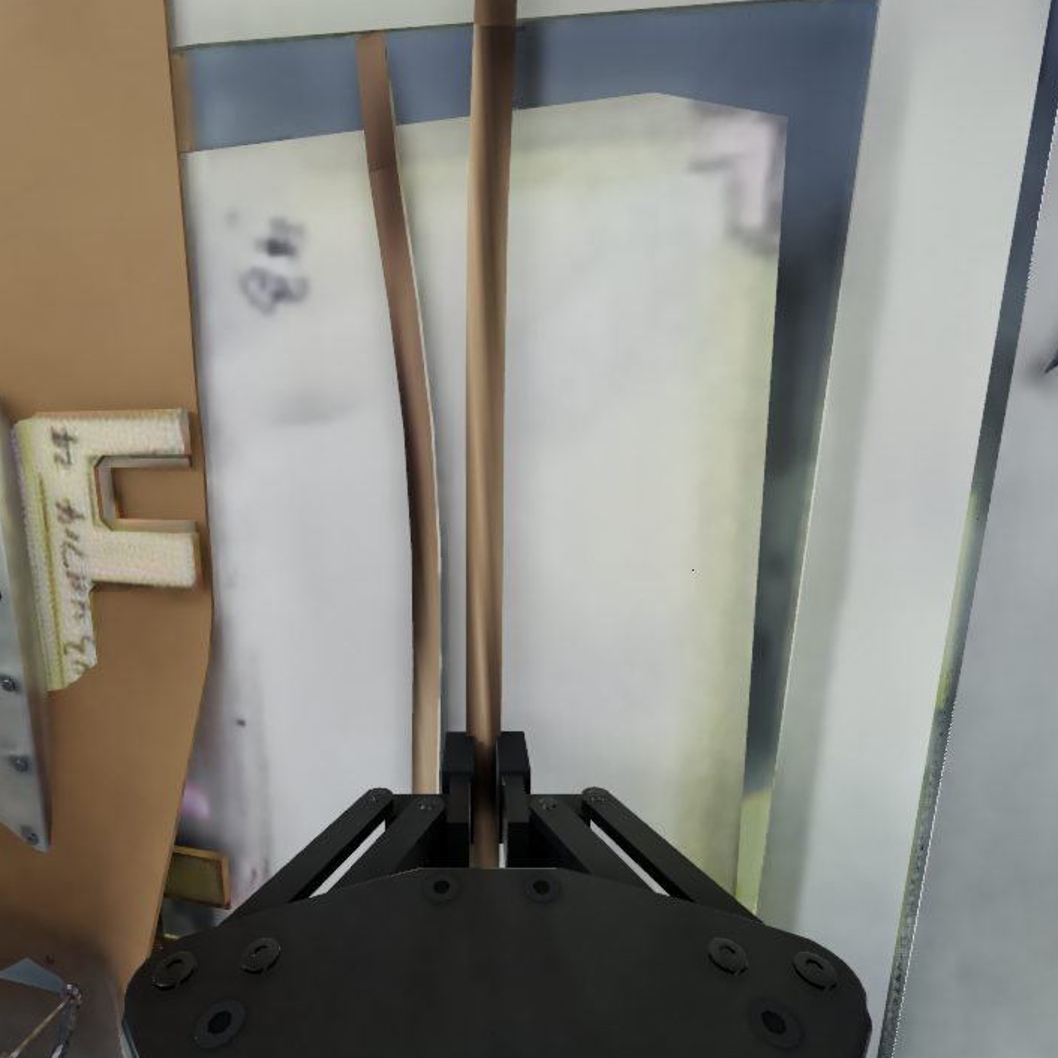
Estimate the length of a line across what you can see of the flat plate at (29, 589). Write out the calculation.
Real span ≈ 15.8 cm
Edges: (24, 419), (39, 851)
Span in pixels = √((39 - 24)² + (851 - 419)²) = 432 px
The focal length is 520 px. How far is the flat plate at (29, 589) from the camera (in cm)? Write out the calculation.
Depth = focal length · real span / span in pixels = 520 · 15.8 / 432 = 19.0 cm
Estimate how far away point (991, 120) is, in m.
0.12
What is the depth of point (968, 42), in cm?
11.7
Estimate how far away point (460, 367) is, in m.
0.15
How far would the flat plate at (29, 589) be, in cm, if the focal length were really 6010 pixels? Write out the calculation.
Depth = focal length · real span / span in pixels = 6010 · 15.8 / 432 = 219.8 cm
